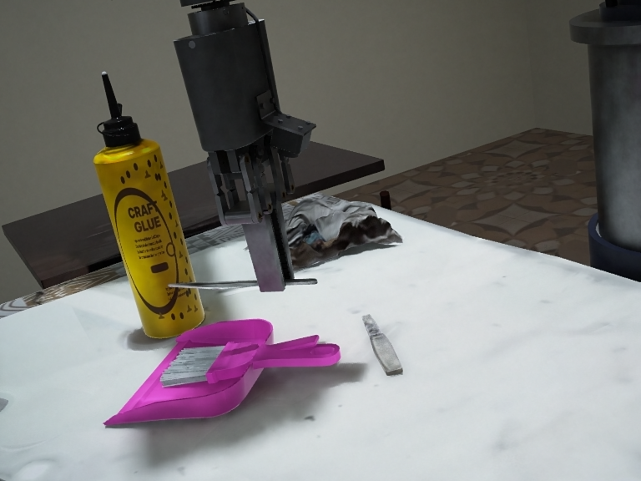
I'd like the distance from the camera to the small pink brush at 209,368.
Approx. 61.8 cm
Camera distance of the crumpled grey rag at 352,226?
Approx. 82.7 cm
Find the distance between the small pink brush at 209,368 and the steel tweezers at 213,286.
Approx. 6.7 cm
